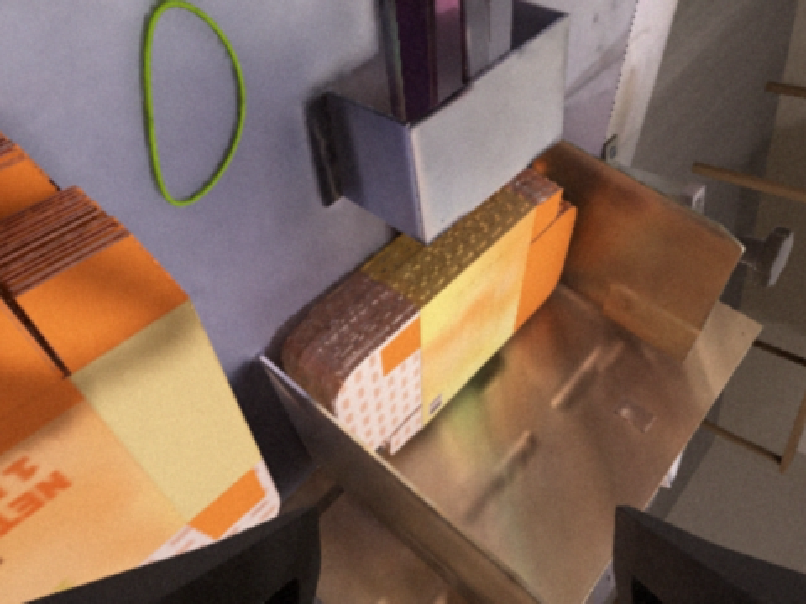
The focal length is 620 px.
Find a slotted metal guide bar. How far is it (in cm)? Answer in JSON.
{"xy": [469, 124], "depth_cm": 22.5}
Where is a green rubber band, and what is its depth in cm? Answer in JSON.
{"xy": [150, 98], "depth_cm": 16.7}
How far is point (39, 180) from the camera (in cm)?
13.3
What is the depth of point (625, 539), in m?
0.113
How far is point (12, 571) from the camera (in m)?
0.155
